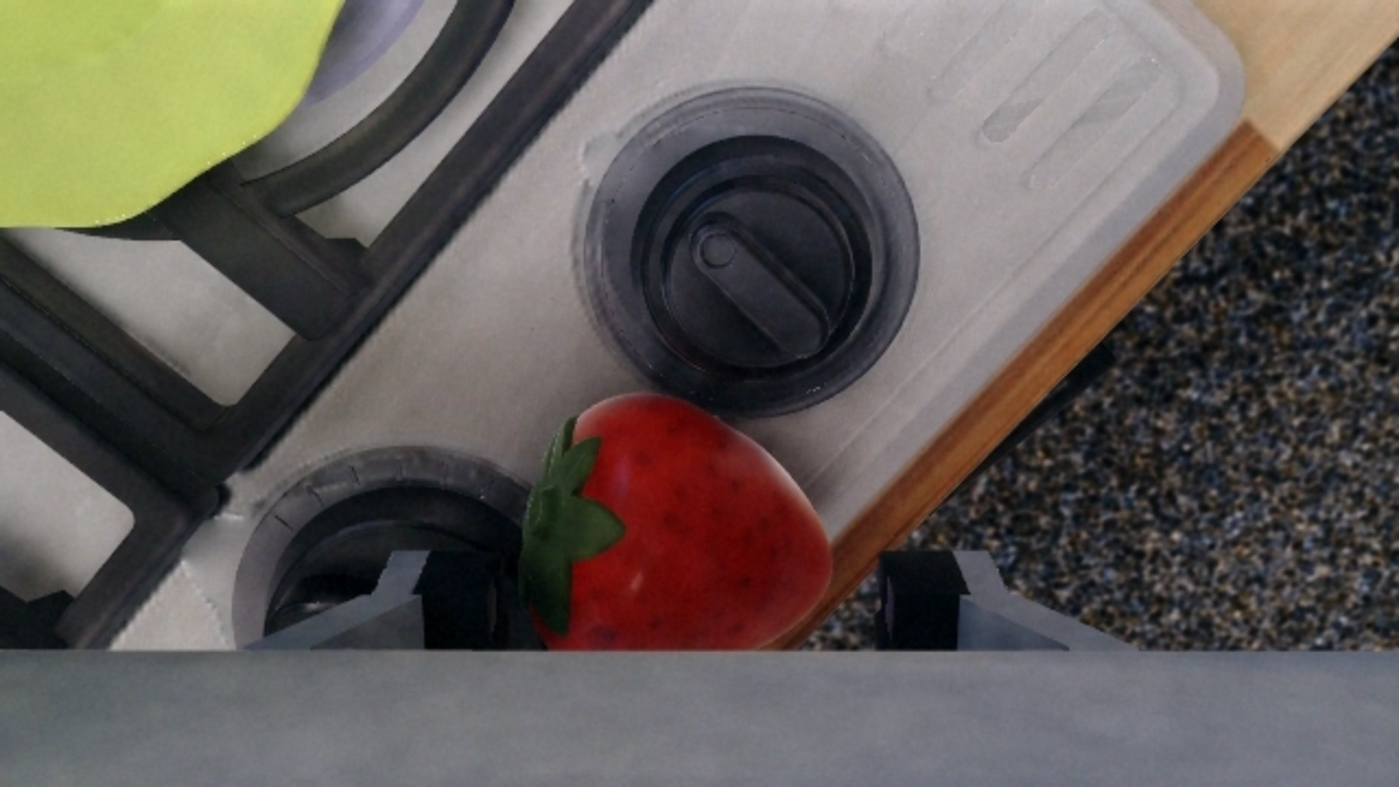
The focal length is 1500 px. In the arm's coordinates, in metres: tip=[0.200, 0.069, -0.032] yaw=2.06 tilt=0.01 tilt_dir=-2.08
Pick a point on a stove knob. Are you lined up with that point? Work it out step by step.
Stove knob: at (750, 283)
Where the gripper would land: (693, 522)
Gap right in the picture ~ 0.008 m
Gap up in the picture ~ 0.043 m
Picture right, in the arm's axes = (cos(yaw), sin(yaw)) = (cos(2.06), sin(2.06)) = (-0.470, 0.883)
Picture up, in the arm's axes = (-sin(yaw), cos(yaw)) = (-0.883, -0.470)
Move = gap right * picture right + gap up * picture up = 0.008 * (-0.470, 0.883) + 0.043 * (-0.883, -0.470) = (-0.042, -0.013) m
Goal = tip + move = (0.200, 0.069) + (-0.042, -0.013) = (0.158, 0.056) m
Length of the move = sqrt((-0.042)**2 + (-0.013)**2) = 0.044 m
Lined up (within 0.02 m)? 0.044 >= 0.02, so no
